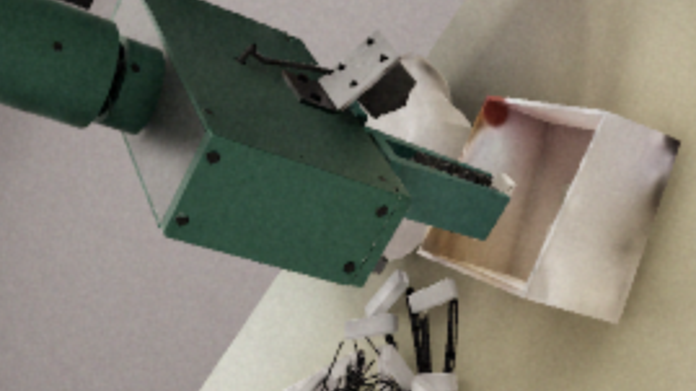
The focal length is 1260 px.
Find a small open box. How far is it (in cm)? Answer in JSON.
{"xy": [591, 252], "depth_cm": 56.2}
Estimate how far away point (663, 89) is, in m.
0.589
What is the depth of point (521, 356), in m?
0.634
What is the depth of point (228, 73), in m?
0.497
